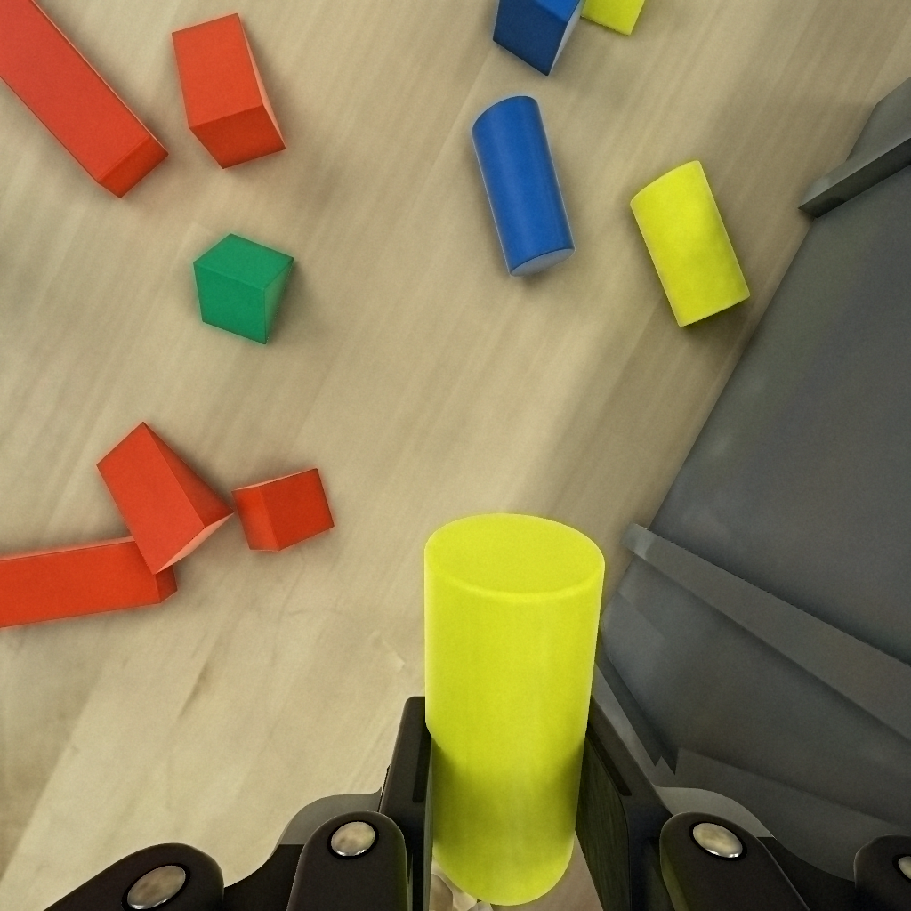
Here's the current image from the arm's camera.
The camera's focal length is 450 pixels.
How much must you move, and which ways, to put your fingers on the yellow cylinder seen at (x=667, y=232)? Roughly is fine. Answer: You'd move 0.08 meters to the right, 0.16 meters up and 0.08 meters forward.
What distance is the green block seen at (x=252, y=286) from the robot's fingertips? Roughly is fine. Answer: The fingertips are 0.18 meters from the green block seen at (x=252, y=286).
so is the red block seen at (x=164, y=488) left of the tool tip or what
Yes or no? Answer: yes
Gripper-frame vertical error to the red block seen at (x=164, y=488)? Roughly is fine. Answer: Approximately 0.05 meters up.
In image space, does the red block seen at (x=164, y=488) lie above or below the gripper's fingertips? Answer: In the picture, the red block seen at (x=164, y=488) is above the gripper's fingertips.
